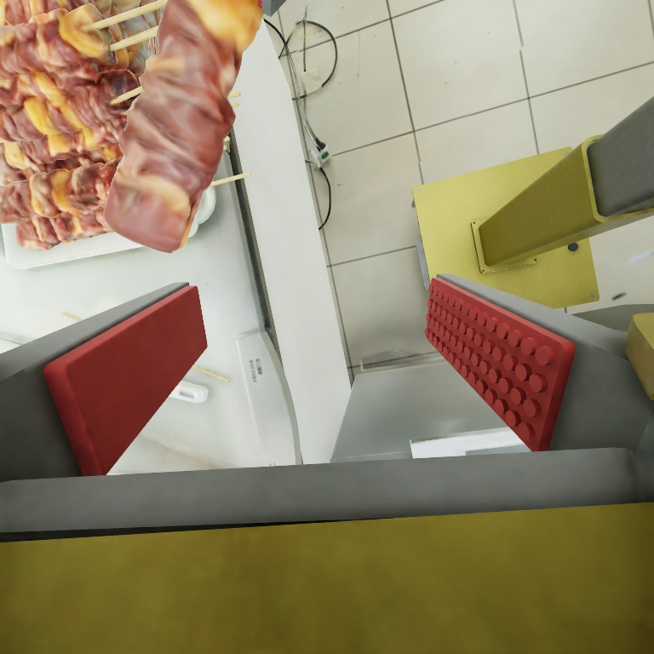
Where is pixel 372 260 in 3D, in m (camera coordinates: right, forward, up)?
(0.201, 1.349, 0.295)

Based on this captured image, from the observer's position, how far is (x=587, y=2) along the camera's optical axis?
3.833 feet

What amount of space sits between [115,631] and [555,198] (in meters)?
0.785

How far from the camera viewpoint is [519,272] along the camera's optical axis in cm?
101.0

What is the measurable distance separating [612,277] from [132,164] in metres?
1.637

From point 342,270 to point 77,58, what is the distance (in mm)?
1113

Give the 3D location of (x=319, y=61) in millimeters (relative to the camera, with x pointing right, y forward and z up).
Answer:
(-31, 1322, 1148)

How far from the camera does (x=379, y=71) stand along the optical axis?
4.235ft

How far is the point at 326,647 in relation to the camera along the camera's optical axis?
0.55 inches

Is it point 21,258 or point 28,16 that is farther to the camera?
point 21,258

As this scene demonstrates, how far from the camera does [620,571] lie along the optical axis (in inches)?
0.66

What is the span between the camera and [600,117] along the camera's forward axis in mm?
1188

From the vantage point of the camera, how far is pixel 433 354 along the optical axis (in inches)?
52.77

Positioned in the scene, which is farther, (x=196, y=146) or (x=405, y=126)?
(x=405, y=126)

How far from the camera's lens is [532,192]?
0.667 metres

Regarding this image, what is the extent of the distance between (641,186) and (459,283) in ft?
1.823

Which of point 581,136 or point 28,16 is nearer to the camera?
point 28,16
